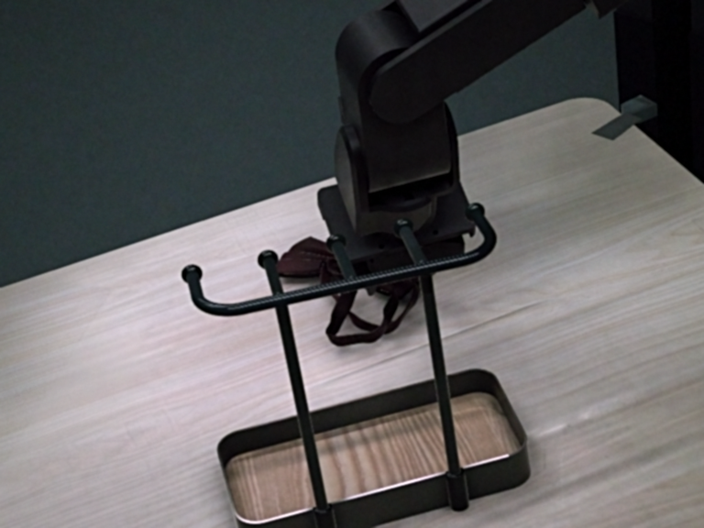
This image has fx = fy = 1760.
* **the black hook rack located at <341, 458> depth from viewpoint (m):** 1.21
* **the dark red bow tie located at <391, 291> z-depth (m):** 1.36
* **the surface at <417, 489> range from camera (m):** 1.16
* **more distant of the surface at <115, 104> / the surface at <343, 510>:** surface at <115, 104>
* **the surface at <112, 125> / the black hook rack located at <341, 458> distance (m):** 1.91
